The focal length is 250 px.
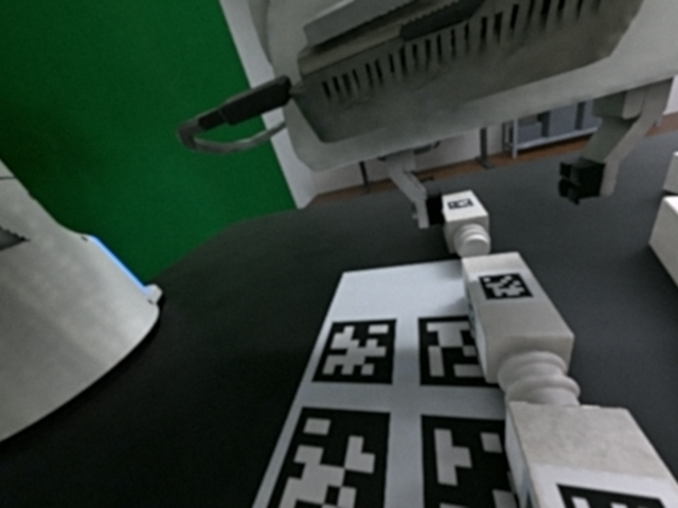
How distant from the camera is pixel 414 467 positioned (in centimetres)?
9.5

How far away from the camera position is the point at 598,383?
99mm

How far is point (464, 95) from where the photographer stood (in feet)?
0.220

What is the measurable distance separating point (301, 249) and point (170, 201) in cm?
76.3

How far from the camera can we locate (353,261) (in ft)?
0.819

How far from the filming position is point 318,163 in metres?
0.130

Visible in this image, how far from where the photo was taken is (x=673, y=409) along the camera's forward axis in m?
0.086

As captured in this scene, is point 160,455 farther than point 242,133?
No

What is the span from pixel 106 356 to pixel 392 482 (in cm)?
21.8

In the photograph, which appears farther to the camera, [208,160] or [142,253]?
[208,160]

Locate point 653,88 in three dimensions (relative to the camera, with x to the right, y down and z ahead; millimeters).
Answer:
(121, -64, 91)

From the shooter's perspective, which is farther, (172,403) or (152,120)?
(152,120)

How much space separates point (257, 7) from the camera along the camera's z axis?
116 millimetres

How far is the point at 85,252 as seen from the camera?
0.218 m

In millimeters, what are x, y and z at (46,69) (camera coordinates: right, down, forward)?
(-685, -434, 623)

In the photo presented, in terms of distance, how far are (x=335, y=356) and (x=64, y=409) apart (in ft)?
0.627

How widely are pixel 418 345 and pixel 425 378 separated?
20 mm
